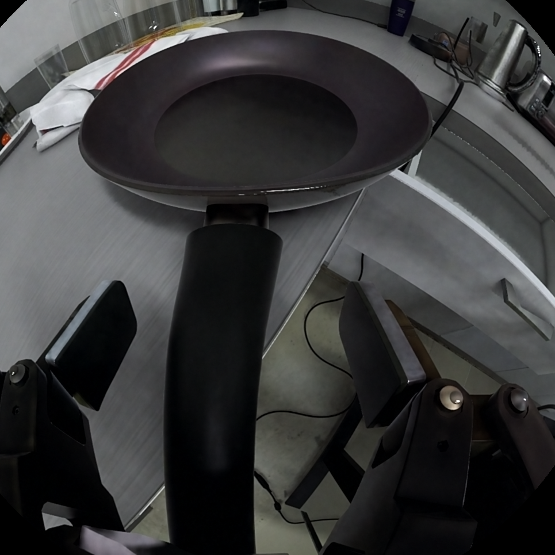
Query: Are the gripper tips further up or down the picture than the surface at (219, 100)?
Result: The gripper tips are further down in the picture.
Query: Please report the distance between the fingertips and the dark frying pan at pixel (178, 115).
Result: The distance from the fingertips to the dark frying pan at pixel (178, 115) is 226 mm.
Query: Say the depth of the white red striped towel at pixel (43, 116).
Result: From the lens, the white red striped towel at pixel (43, 116) is about 194 mm away.
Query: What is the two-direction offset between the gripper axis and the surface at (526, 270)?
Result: In the end effector's frame, pointing the fingers straight at the surface at (526, 270) calls for a shift of 360 mm right and 56 mm down.
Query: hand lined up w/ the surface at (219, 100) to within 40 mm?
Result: nope
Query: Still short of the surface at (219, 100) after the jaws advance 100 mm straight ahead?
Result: yep
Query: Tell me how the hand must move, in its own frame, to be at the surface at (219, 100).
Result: In the gripper's frame, the offset from the fingertips to the surface at (219, 100) is 40 mm left, 92 mm up and 213 mm forward.
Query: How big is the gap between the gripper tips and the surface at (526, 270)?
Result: Right now, the surface at (526, 270) is 377 mm from the gripper tips.
